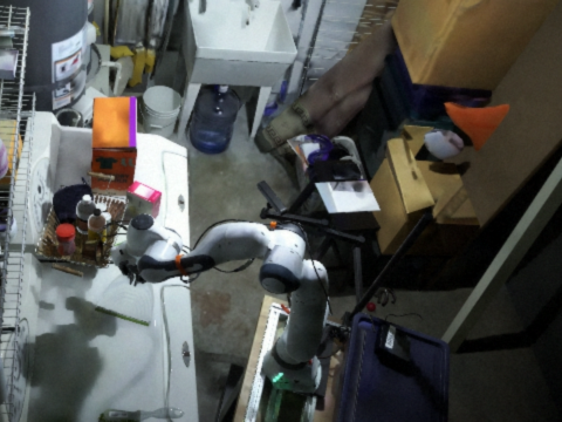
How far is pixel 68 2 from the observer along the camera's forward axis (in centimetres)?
232.3

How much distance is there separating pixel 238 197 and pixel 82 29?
1.567 m

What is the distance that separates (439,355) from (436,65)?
1442 millimetres

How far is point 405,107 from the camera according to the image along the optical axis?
3275 mm

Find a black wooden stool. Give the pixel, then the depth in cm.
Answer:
[323,174], 318.3 cm

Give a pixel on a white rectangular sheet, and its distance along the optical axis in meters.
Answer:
[335,202], 3.079 meters

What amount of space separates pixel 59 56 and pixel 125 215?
28.69 inches

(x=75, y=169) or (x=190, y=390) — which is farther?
(x=75, y=169)

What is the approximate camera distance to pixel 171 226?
2465 millimetres

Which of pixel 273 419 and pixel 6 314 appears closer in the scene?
pixel 6 314

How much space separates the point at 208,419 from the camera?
2925 mm

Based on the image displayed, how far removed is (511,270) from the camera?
3.091 m

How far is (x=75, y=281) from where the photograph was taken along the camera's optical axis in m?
2.170

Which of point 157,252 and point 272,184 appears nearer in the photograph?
point 157,252

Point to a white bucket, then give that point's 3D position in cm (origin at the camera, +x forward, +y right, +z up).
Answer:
(162, 126), at (383.4, -75.8, 54.1)

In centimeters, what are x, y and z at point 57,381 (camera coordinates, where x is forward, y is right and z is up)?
(194.4, -72.8, -55.6)

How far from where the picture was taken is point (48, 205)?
7.555 ft

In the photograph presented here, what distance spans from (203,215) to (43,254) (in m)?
1.602

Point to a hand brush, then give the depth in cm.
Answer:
(122, 415), 189.2 cm

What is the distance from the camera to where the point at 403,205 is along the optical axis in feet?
10.309

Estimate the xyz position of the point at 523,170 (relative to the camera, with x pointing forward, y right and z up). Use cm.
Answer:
(298.3, 116.7, 19.4)
